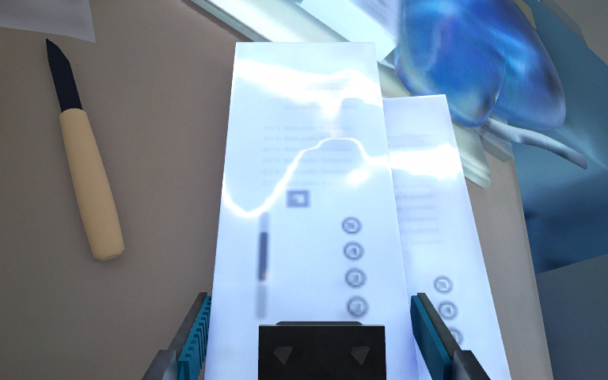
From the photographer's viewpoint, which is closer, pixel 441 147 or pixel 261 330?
pixel 261 330

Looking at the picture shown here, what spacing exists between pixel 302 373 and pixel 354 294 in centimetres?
10.5

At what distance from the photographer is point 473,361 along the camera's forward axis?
5.63 inches

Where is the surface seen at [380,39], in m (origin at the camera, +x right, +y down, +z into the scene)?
(0.065, -0.127, 0.361)

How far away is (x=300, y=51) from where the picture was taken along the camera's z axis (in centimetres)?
26.6

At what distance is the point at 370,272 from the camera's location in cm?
19.6

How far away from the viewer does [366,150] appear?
0.230 m

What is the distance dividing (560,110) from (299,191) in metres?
0.426

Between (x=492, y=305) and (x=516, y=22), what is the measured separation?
1.391 ft

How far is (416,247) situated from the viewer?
23.2cm

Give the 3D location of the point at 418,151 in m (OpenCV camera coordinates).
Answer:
(0.070, -0.024, 0.262)

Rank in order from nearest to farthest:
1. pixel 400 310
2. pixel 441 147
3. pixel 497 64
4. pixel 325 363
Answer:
pixel 325 363 < pixel 400 310 < pixel 441 147 < pixel 497 64

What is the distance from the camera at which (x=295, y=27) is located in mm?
324

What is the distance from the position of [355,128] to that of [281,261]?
8.7 centimetres

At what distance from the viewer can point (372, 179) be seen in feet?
0.725

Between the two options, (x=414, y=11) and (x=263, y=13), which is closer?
(x=263, y=13)

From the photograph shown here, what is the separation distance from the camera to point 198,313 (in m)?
0.181
